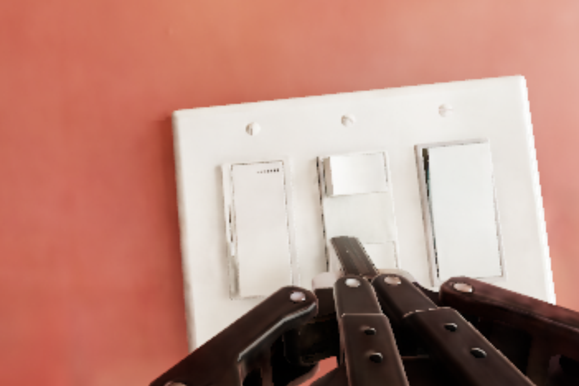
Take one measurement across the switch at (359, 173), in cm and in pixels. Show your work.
Actual size ≈ 2.9 cm
Endpoints: (325, 177), (385, 171)
Apparent size = √((385 − 325)² + (177 − 171)²) = 60 px
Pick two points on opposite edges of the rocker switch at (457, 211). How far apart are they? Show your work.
Actual size ≈ 2.8 cm
Endpoints: (430, 214), (493, 209)
Apparent size = √((493 − 430)² + (214 − 209)²) = 63 px
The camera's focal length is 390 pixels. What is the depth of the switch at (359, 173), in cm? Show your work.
Depth = focal length × actual size / apparent size = 390 × 2.9 / 60 = 18.9 cm
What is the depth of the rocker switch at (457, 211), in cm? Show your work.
Depth = focal length × actual size / apparent size = 390 × 2.8 / 63 = 17.3 cm
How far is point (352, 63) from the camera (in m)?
0.195
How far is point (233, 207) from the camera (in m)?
0.185
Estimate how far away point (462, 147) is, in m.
0.175
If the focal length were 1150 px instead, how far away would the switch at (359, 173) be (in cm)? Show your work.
Depth = focal length × actual size / apparent size = 1150 × 2.9 / 60 = 55.6 cm
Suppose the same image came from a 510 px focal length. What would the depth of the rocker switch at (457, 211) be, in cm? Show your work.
Depth = focal length × actual size / apparent size = 510 × 2.8 / 63 = 22.7 cm
